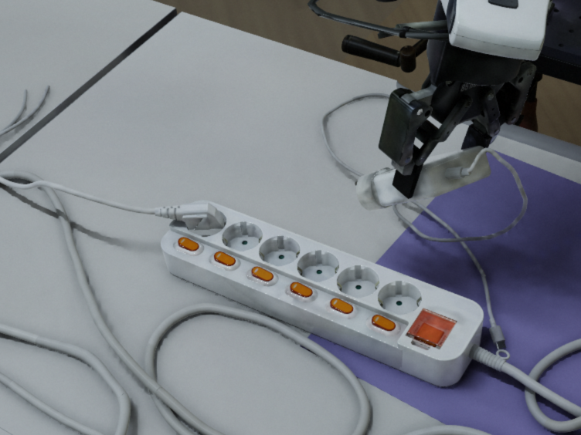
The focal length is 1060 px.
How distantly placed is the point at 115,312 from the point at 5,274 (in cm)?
13.0

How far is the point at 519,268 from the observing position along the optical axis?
3.328ft

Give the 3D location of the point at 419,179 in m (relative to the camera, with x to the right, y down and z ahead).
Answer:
(0.106, -0.031, 0.875)

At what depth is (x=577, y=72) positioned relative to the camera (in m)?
1.157

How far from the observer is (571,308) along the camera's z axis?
38.38 inches

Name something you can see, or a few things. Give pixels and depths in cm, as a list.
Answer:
- white plug (208, 222): 102.1 cm
- thick power cord (157, 390): 91.7 cm
- white power strip (245, 253): 99.8 cm
- grey cord (45, 96): 125.9 cm
- thin white cable (496, 335): 94.9 cm

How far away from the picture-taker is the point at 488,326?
96.6 cm

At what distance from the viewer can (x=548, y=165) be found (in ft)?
3.661

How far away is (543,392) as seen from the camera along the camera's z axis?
88.7 cm

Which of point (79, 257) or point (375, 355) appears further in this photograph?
point (79, 257)

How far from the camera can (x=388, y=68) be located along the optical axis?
8.035 feet

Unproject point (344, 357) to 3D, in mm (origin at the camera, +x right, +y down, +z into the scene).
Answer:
(49, 126, 953)

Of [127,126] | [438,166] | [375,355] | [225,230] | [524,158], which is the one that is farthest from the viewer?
[127,126]

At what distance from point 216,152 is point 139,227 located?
0.134m

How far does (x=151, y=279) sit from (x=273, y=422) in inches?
8.34

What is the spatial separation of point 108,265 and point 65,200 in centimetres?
11.6

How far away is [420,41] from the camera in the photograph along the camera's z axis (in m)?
1.278

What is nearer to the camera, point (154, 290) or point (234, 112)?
point (154, 290)
